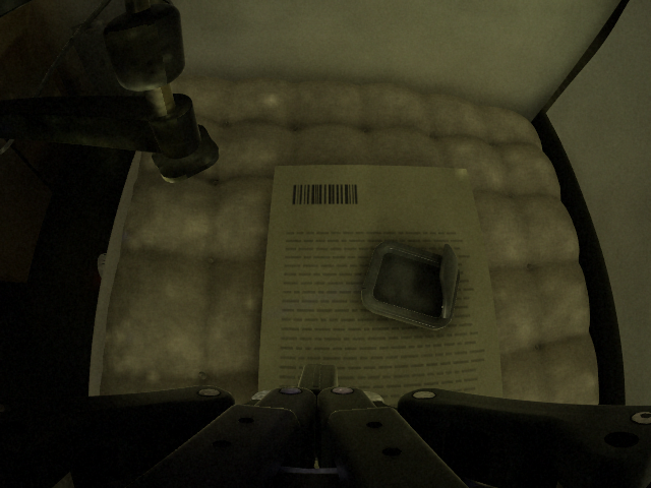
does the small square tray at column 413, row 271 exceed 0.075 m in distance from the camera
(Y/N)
Y
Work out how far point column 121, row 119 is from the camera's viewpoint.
13.4 cm
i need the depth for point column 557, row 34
23.1 cm
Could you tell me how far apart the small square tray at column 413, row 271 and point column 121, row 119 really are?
17.7 cm
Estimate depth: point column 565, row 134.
28.4 cm
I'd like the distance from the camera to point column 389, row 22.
25.2 cm
